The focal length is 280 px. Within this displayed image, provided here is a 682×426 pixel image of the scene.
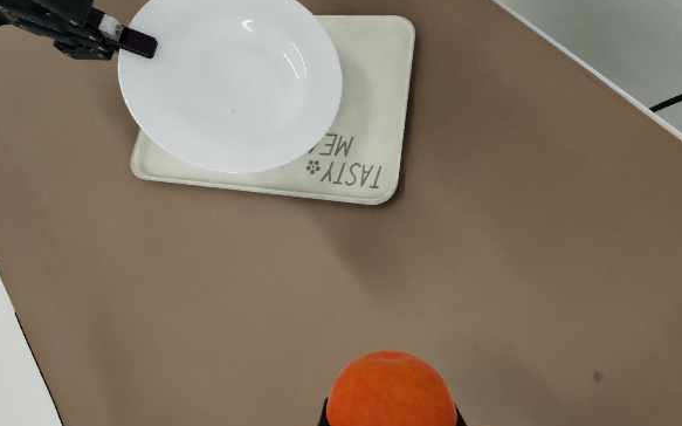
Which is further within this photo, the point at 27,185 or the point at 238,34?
the point at 27,185

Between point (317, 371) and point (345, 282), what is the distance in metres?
0.104

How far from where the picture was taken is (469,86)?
0.339m

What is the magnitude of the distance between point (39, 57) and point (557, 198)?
840 millimetres

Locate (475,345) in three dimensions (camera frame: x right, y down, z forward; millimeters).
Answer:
(151, 144, 297)

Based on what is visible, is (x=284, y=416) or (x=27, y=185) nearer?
(x=284, y=416)

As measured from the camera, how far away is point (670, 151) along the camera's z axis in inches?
10.75

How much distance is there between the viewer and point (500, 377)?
287 millimetres

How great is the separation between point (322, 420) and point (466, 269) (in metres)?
0.227

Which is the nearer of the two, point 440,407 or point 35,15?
point 440,407

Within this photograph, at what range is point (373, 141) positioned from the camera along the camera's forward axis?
356 millimetres

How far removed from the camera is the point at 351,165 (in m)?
0.359

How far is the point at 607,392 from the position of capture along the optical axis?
0.261m

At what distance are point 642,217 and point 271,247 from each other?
43.3 centimetres

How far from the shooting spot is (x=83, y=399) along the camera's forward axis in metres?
0.404

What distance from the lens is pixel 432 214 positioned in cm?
32.8

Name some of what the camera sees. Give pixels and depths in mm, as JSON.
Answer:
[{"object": "white plate", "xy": [232, 89], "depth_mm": 328}]

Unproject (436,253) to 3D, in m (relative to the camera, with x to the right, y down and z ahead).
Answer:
(0.118, 0.046, 0.320)
